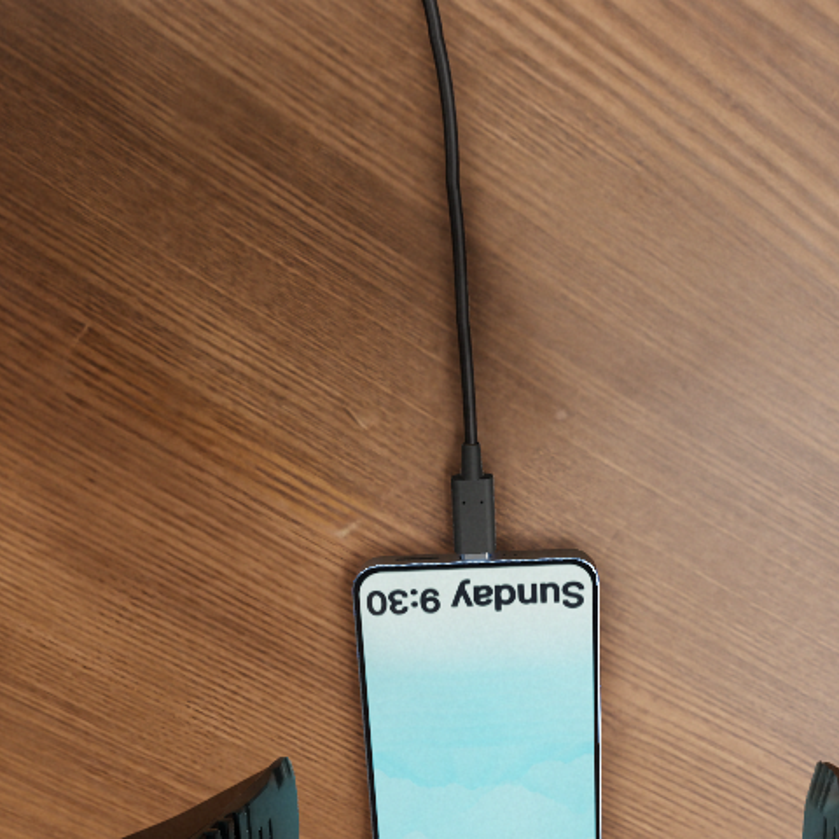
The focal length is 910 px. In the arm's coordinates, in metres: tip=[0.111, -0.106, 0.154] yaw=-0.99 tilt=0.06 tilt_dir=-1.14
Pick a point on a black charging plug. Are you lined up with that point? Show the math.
Black charging plug: pixel (465, 518)
Spot straight below the gripper: (533, 576)
Gap right in the image ≈ -0.018 m
Gap up in the image ≈ 0.018 m
Image right, in the arm's axes = (cos(yaw), sin(yaw)) = (cos(-0.99), sin(-0.99)) = (0.549, -0.836)
Image up, in the arm's axes = (-sin(yaw), cos(yaw)) = (0.836, 0.549)
Move = gap right × image right + gap up × image up = -0.018 × (0.549, -0.836) + 0.018 × (0.836, 0.549) = (0.005, 0.025) m
Goal = tip + move = (0.111, -0.106) + (0.005, 0.025) = (0.116, -0.081) m
Distance to move = √(0.005² + 0.025²) = 0.025 m
Lined up (within 0.02 m)? 0.025 ≥ 0.02, so no
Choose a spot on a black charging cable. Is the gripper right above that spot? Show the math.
Black charging cable: pixel (455, 212)
Spot straight below the gripper: (533, 576)
Gap right in the image ≈ -0.020 m
Gap up in the image ≈ 0.101 m
Image right, in the arm's axes = (cos(yaw), sin(yaw)) = (cos(-0.99), sin(-0.99)) = (0.549, -0.836)
Image up, in the arm's axes = (-sin(yaw), cos(yaw)) = (0.836, 0.549)
Move = gap right × image right + gap up × image up = -0.020 × (0.549, -0.836) + 0.101 × (0.836, 0.549) = (0.073, 0.072) m
Goal = tip + move = (0.111, -0.106) + (0.073, 0.072) = (0.184, -0.034) m
Distance to move = √(0.073² + 0.072²) = 0.103 m
Lined up (within 0.02 m)? 0.103 ≥ 0.02, so no
